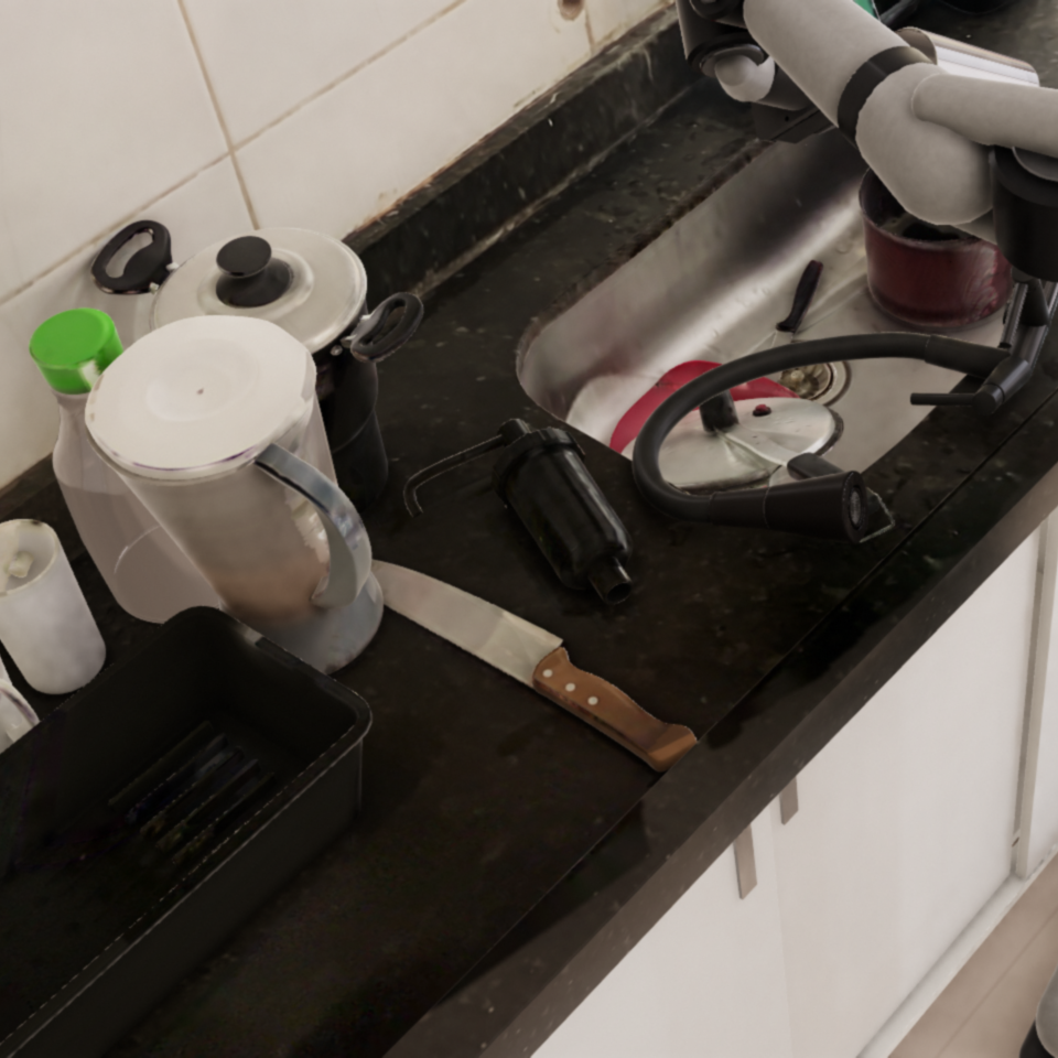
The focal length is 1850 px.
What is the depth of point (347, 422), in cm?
129.9
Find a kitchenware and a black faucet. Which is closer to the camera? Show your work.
Kitchenware: pixel (181, 413), depth ≈ 112.5 cm
Black faucet: pixel (952, 355), depth ≈ 140.5 cm
Depths: 112.5 < 140.5
Closer to the camera: kitchenware
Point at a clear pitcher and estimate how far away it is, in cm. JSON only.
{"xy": [299, 553], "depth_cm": 119.3}
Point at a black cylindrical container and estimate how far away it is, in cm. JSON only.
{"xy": [527, 464], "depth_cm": 131.4}
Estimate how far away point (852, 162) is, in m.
1.770
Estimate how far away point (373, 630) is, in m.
1.293
